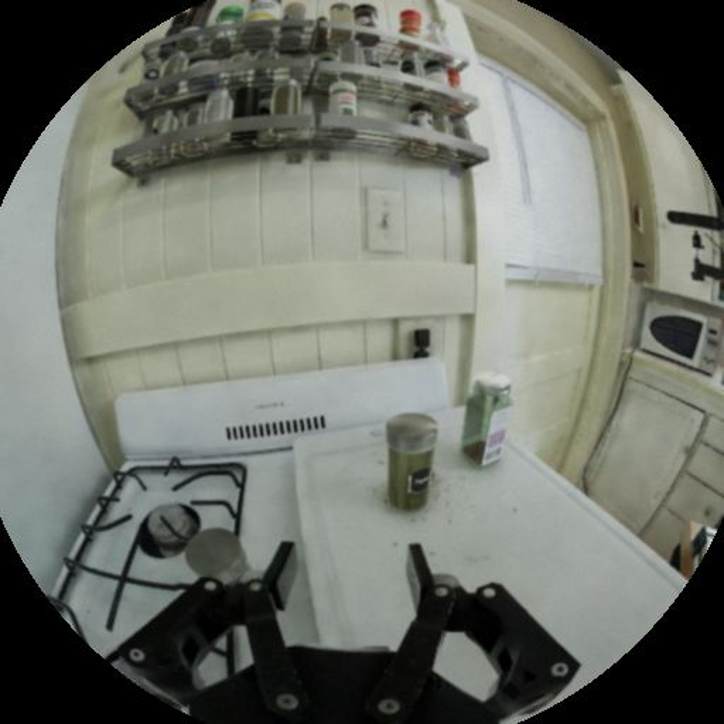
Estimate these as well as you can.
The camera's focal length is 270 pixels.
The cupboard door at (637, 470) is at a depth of 770mm.
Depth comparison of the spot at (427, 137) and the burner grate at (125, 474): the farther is the spot at (427, 137).
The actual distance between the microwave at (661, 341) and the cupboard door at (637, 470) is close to 643mm.
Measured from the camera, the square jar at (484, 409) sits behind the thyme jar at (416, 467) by 47mm.
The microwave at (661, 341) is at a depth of 724mm.
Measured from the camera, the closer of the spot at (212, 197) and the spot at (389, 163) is the spot at (212, 197).
